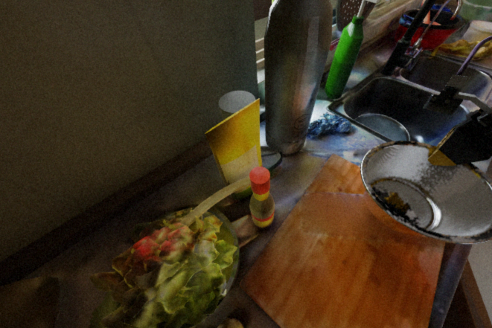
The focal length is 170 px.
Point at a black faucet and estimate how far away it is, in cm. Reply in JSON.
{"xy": [390, 65], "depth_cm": 68.4}
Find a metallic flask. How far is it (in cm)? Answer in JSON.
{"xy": [290, 44], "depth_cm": 26.4}
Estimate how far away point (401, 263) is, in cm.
31.6
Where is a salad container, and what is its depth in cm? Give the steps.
Position in the image: (184, 242)
Edges: (160, 216), (204, 320)
Apparent size = √((204 − 160)² + (320 − 216)²) = 113 px
Actual size ≈ 16.8 cm
Depth = focal length × actual size / apparent size = 170 × 16.8 / 113 = 25.3 cm
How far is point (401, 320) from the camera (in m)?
0.272
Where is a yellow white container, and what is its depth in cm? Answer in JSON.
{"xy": [236, 134], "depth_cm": 26.0}
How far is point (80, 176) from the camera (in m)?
0.331
